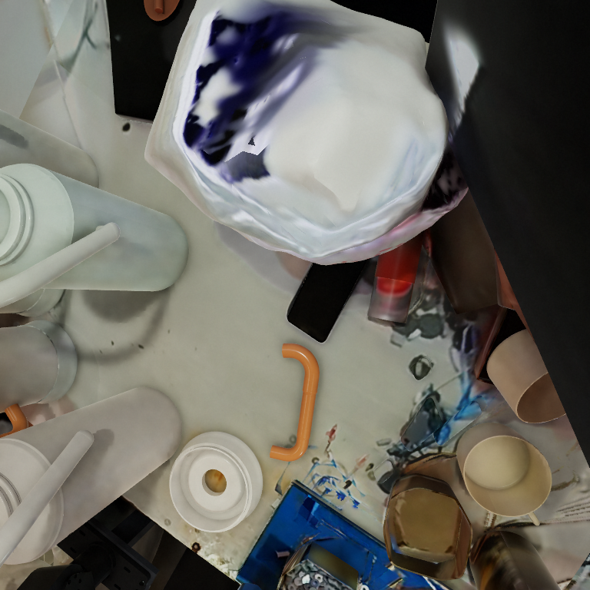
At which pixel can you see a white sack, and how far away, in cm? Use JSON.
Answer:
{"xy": [270, 91], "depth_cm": 29.8}

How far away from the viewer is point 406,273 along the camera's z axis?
1.919 ft

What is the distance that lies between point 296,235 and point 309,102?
0.327 feet

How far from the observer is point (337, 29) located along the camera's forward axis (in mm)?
343

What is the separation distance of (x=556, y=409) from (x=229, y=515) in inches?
21.25

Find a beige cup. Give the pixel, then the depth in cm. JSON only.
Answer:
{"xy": [515, 489], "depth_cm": 58.8}

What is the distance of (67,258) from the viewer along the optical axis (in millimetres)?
418

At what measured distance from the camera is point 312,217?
11.11 inches

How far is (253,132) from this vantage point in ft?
0.95

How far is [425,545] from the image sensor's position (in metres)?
0.62

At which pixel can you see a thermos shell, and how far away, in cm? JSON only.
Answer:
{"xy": [100, 240], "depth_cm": 46.1}

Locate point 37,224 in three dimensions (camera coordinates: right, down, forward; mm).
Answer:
(-278, -76, 429)

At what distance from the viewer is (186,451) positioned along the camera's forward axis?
67.8 cm

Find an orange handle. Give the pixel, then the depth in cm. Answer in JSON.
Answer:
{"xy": [303, 442], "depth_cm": 65.3}

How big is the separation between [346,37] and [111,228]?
331 millimetres

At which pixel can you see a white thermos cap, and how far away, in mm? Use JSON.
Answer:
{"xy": [221, 516], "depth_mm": 692}

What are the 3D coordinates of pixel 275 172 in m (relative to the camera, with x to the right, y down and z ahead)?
(-0.013, -0.081, 0.263)

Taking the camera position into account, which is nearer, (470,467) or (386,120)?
(386,120)

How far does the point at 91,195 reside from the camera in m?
0.50

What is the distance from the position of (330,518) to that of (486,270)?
18.28 inches

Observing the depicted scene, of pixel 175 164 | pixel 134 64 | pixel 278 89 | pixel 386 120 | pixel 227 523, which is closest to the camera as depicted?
pixel 386 120

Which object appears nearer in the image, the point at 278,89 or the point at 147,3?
the point at 278,89
